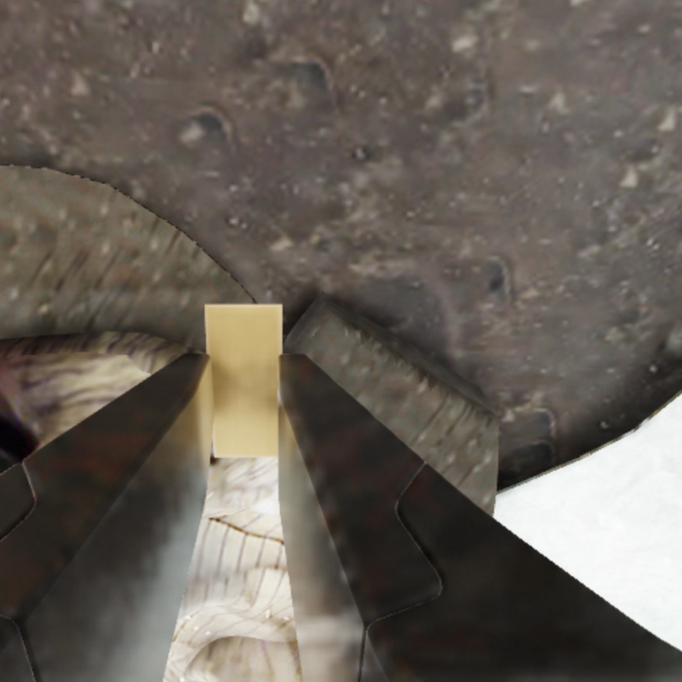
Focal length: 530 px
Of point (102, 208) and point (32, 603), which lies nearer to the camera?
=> Point (32, 603) is the nearer one.
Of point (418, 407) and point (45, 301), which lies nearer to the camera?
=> Point (45, 301) is the nearer one.
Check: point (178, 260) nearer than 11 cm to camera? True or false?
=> false
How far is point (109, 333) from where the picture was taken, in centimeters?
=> The depth is 14.8 cm.
